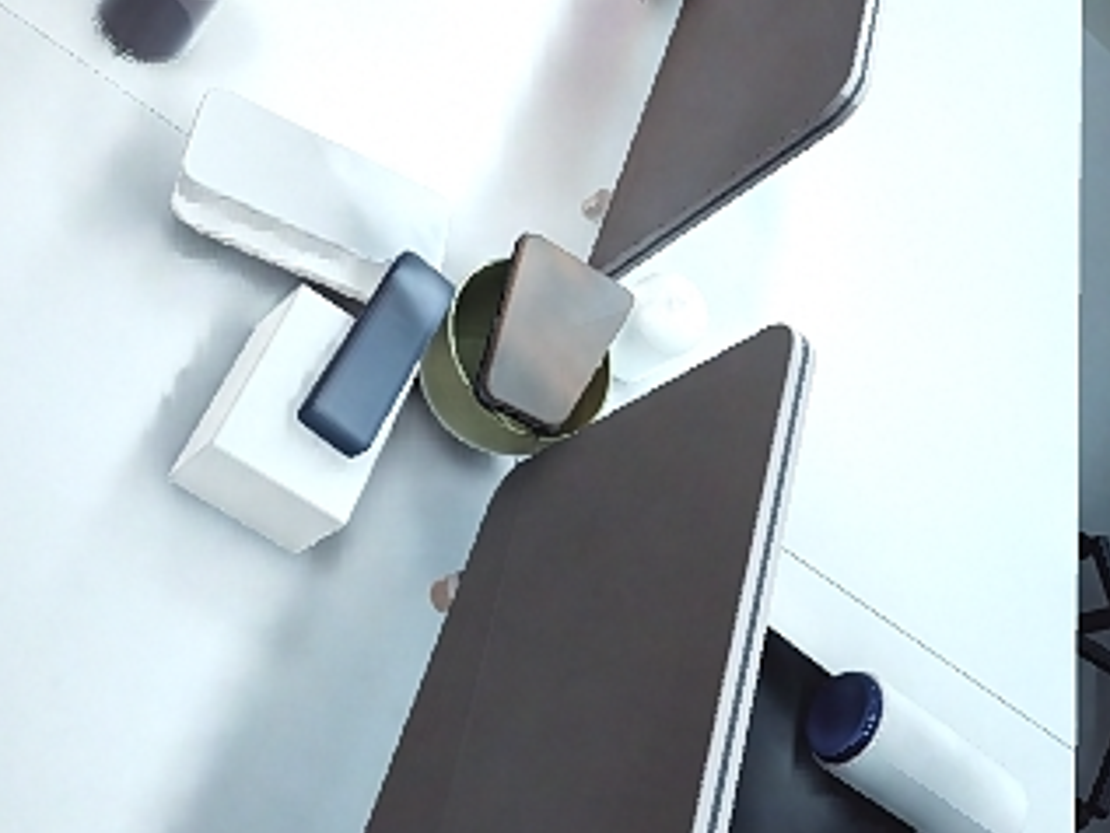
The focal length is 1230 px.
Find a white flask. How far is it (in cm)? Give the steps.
Location: (852, 733)
Edge pixels: (888, 811), (946, 725)
Span in the image = √((946 − 888)² + (811 − 725)²) = 104 px
Real span ≈ 8.3 cm
Distance = focal length × real span / span in the image = 1230 × 8.3 / 104 = 98.2 cm
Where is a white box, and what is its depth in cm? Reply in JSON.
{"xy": [225, 453], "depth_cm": 74.9}
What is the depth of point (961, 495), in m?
1.30
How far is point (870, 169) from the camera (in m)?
1.47
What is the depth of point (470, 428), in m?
0.89
